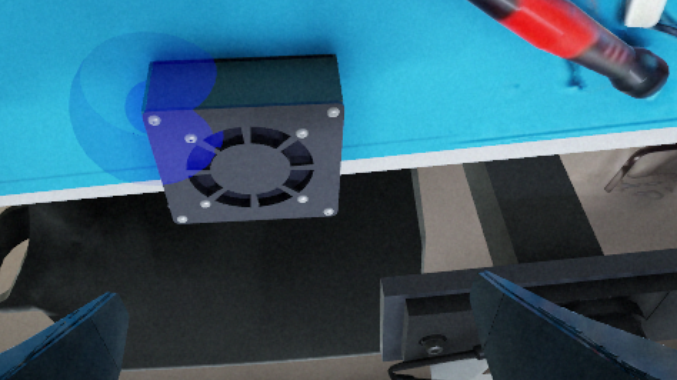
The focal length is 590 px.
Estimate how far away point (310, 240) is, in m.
0.903
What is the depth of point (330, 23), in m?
0.190
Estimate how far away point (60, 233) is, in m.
0.867
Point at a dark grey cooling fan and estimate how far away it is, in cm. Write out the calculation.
Position in the image: (213, 127)
Endpoints: (70, 121), (342, 140)
Size in pixels = sqrt((342 - 70)^2 + (140 - 121)^2) = 273 px
Physical size ≈ 8.7 cm
Depth = focal length * physical size / size in pixels = 590 * 8.7 / 273 = 18.8 cm
